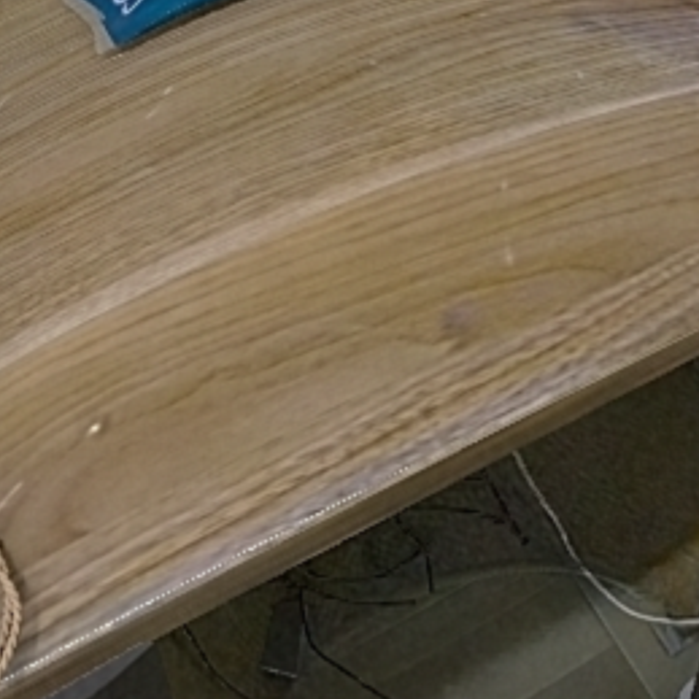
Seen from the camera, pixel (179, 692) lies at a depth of 38.7 inches.
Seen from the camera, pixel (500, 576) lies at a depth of 41.0 inches.
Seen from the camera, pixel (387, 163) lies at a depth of 11.2 inches.
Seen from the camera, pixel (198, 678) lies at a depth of 39.1 inches.
